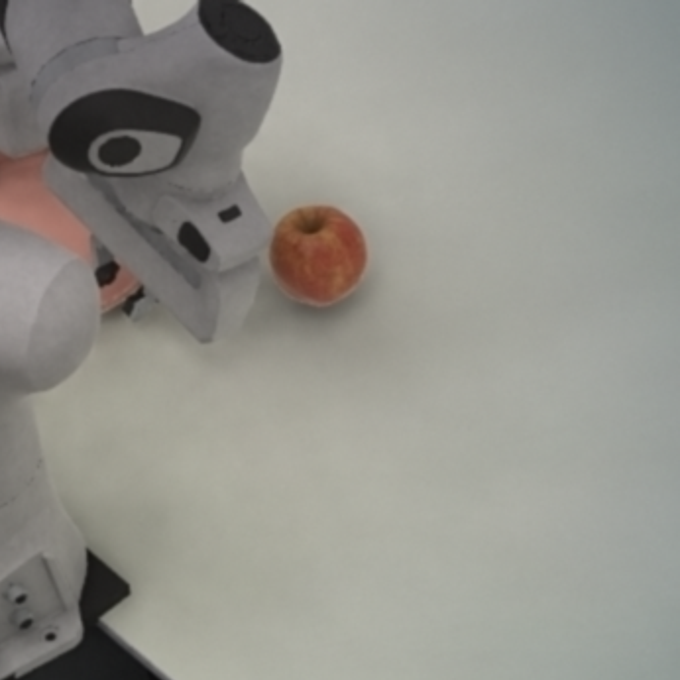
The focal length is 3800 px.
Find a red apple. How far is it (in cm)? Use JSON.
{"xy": [325, 238], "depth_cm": 290.1}
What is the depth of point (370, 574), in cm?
278.4
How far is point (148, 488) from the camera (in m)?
2.864
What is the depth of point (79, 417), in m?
2.917
